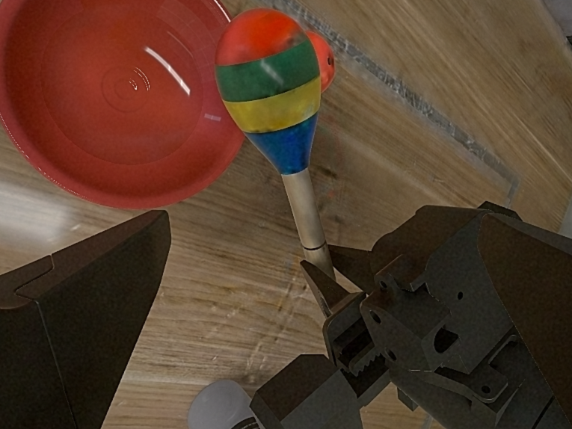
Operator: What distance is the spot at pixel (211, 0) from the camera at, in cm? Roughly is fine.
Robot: It's 27 cm away.
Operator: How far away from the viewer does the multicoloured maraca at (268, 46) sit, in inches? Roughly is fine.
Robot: That's 7 in.
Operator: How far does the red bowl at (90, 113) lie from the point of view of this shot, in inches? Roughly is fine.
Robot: The depth is 11 in.
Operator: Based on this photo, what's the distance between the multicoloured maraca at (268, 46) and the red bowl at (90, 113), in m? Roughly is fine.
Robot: It's about 0.17 m.
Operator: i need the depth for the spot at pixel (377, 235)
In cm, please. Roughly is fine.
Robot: 50 cm, roughly.
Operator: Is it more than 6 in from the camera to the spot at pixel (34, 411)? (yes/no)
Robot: No.
